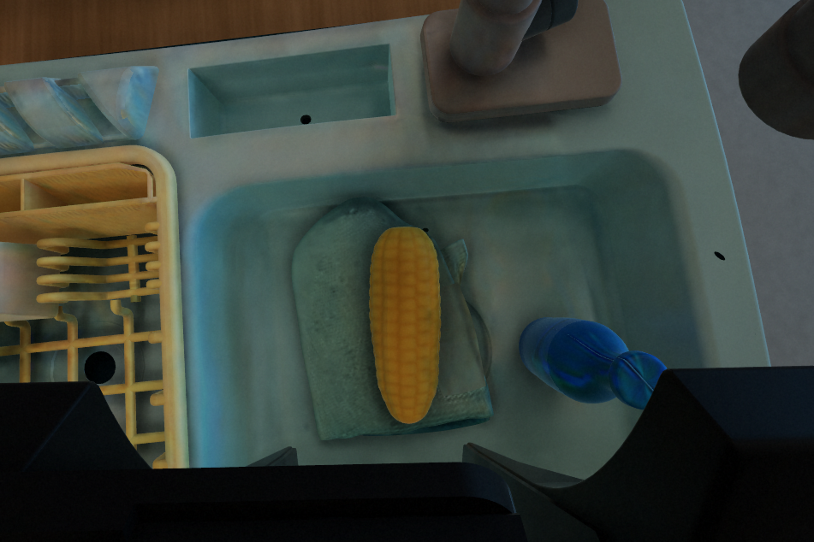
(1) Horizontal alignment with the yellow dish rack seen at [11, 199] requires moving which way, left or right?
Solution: Left
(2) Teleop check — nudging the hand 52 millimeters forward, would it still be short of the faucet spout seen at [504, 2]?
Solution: Yes
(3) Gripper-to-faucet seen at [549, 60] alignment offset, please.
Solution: Right by 74 millimeters, up by 100 millimeters
